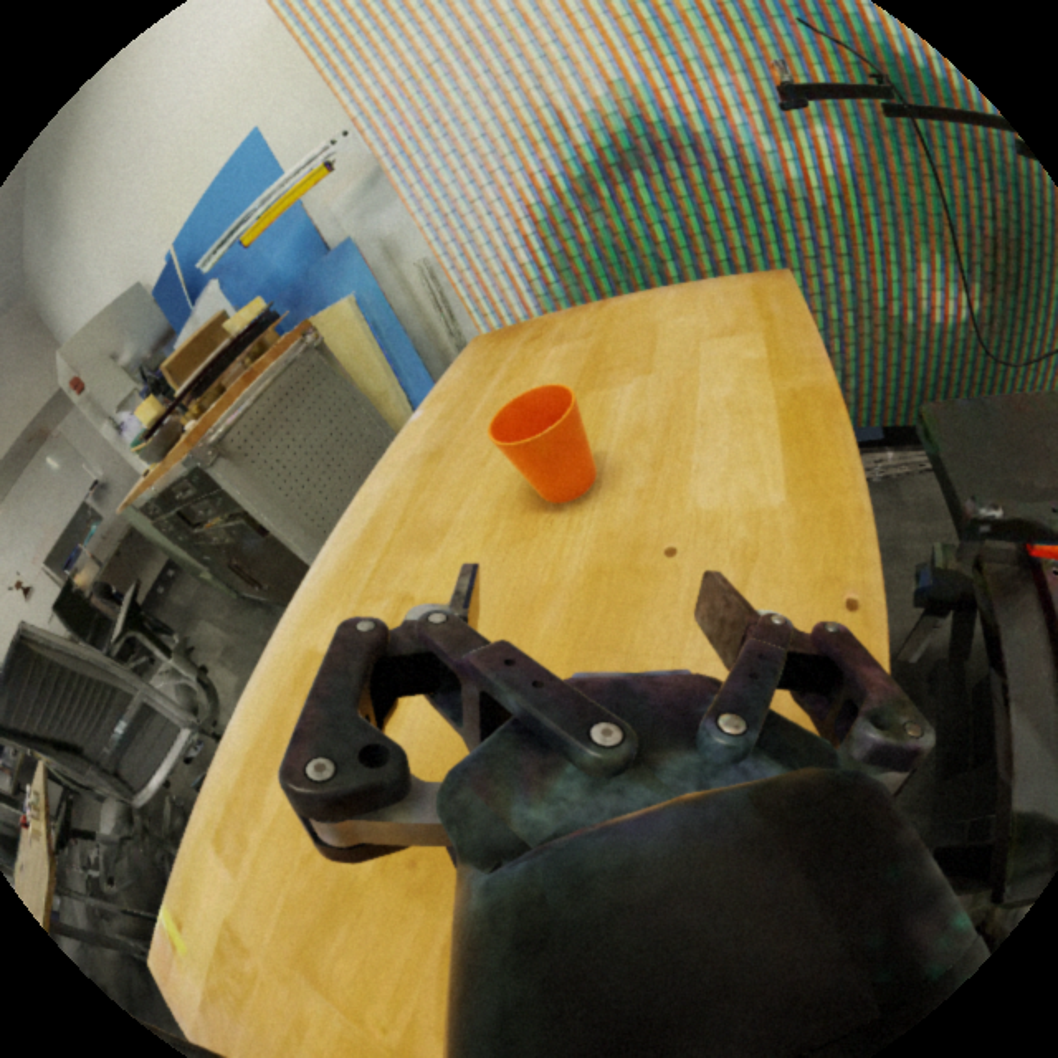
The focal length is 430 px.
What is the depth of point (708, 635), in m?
0.148
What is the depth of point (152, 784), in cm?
80.6
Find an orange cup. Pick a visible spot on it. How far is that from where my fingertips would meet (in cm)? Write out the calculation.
Where the fingertips would meet: pixel (589, 575), depth ≈ 17.1 cm
Orange cup: pixel (557, 432), depth ≈ 31.7 cm
Forward = object depth - fingertip depth = 31.7 - 17.1 = 14.6 cm
Right of the fingertips ≈ -0.2 cm
Down from the fingertips ≈ -9.1 cm
Total distance = sqrt(forward^2 + right^2 + down^2) = sqrt(14.6^2 + (-0.2)^2 + (-9.1)^2) = 17.2 cm
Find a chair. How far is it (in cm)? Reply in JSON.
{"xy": [71, 680], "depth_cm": 63.4}
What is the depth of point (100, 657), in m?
0.703
